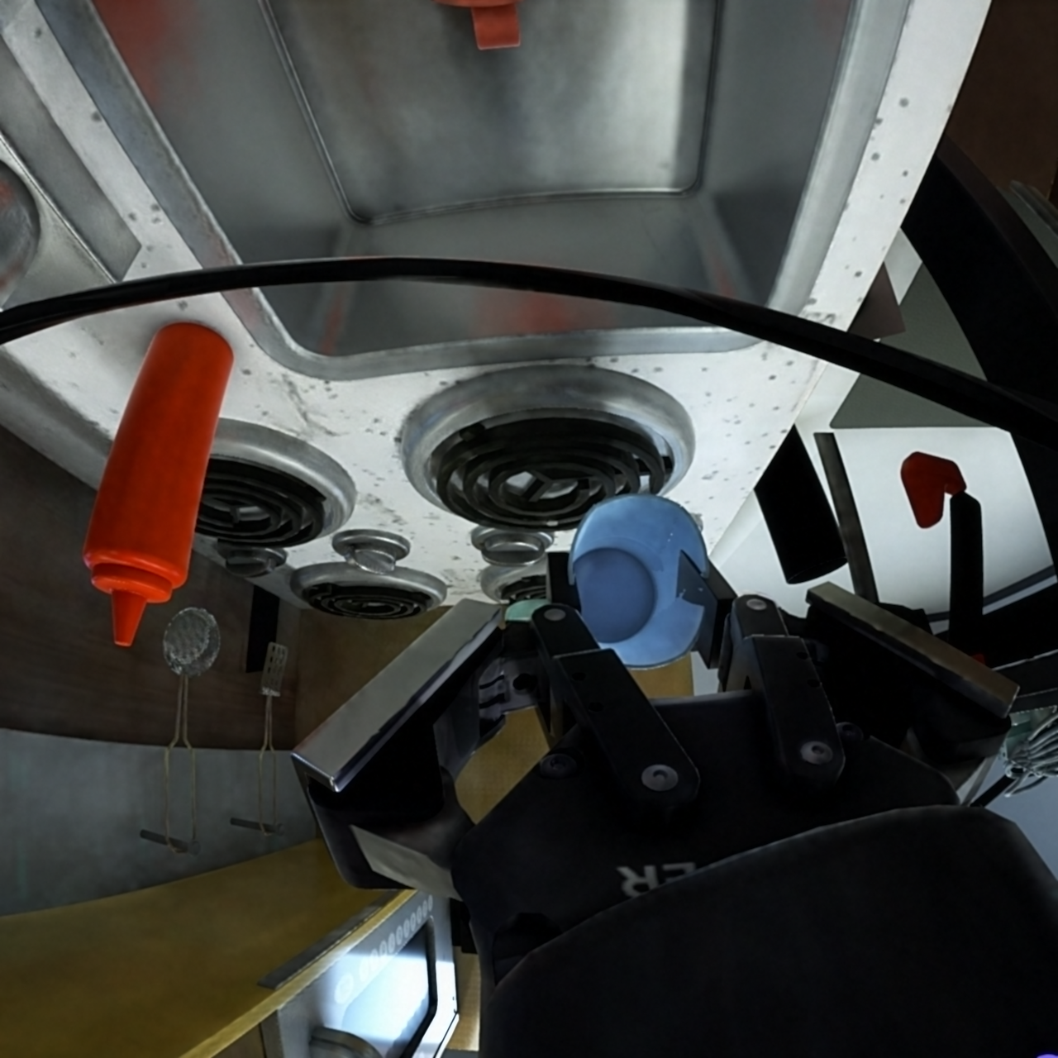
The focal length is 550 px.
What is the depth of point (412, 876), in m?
0.07
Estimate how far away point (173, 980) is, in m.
0.13
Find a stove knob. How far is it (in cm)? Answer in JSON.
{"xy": [241, 560], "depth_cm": 34.8}
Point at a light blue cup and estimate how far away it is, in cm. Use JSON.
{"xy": [642, 577], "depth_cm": 20.8}
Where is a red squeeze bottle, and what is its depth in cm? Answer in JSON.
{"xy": [168, 433], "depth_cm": 13.6}
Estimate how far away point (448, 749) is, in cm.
9.8
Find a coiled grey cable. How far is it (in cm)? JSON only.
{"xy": [1033, 754], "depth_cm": 22.1}
